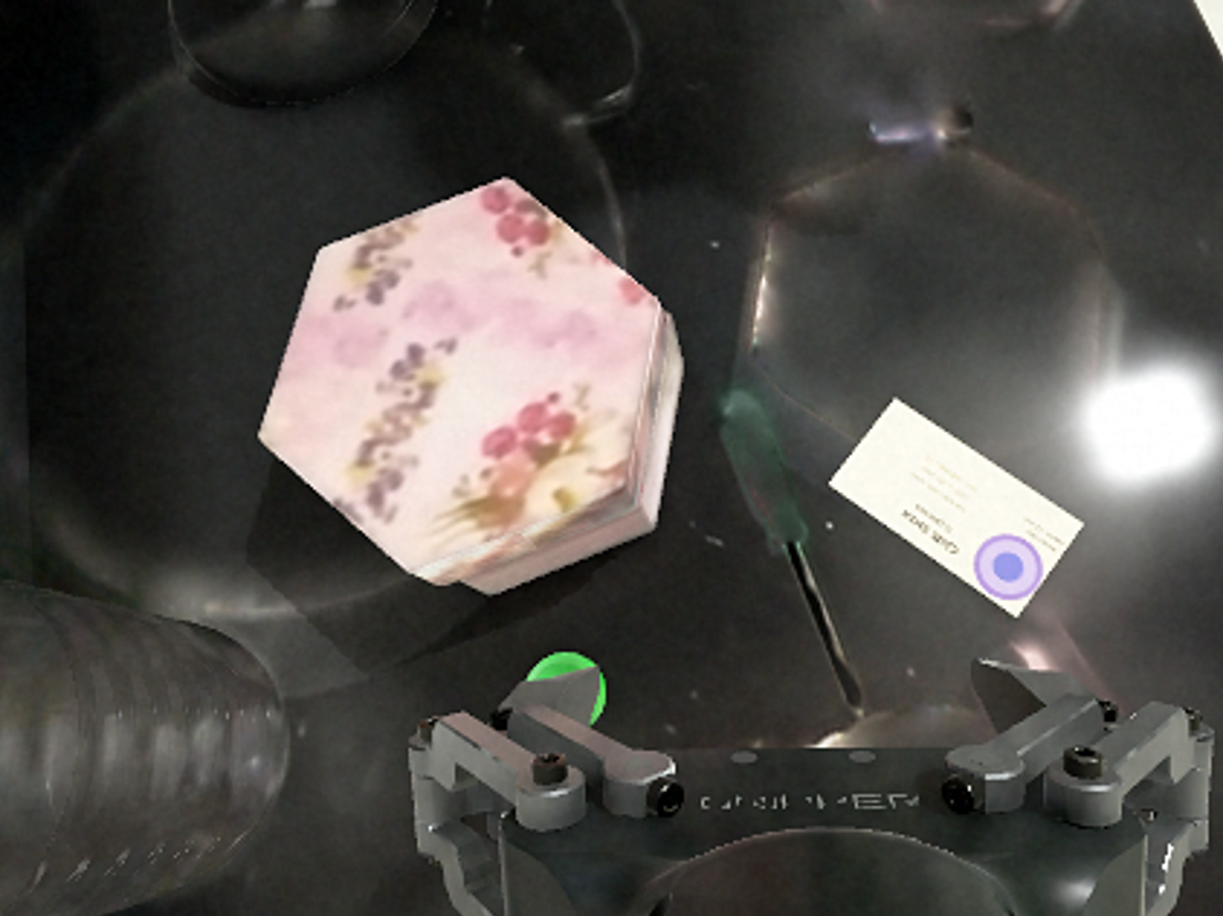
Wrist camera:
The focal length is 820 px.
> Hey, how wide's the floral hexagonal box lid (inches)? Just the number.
6.1
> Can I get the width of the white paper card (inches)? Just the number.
1.9
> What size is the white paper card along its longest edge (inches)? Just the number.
3.6
